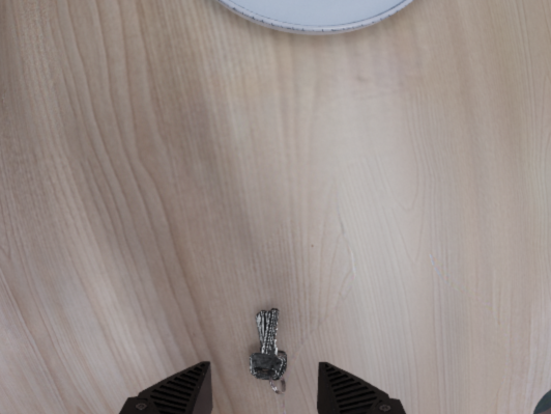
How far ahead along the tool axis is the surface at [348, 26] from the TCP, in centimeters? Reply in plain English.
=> The approach depth from the fingertips to the surface at [348, 26] is about 2.0 cm.
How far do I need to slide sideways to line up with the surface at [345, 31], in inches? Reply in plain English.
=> Taken left-right from the claw, the surface at [345, 31] is located 1.8 in to the right.
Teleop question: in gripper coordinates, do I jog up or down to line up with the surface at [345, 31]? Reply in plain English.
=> In the gripper frame, pointing straight at the surface at [345, 31] requires the gripper to move up.
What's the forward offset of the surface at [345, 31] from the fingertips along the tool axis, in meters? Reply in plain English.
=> Ignoring sideways offset, the surface at [345, 31] is ahead of the fingertips along the approach axis by 0.032 m.
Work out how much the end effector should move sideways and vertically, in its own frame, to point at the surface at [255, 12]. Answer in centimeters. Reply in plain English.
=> Aligning the claw with the surface at [255, 12] in the gripper's own frame takes 0.6 cm to the left and 19.6 cm up.
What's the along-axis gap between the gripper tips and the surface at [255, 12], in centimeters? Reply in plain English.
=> The forward distance from the fingertips along the gripper's pointing direction to the surface at [255, 12] is 2.2 cm.
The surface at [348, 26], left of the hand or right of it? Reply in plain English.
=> In this image, the surface at [348, 26] sits on the gripper's right.
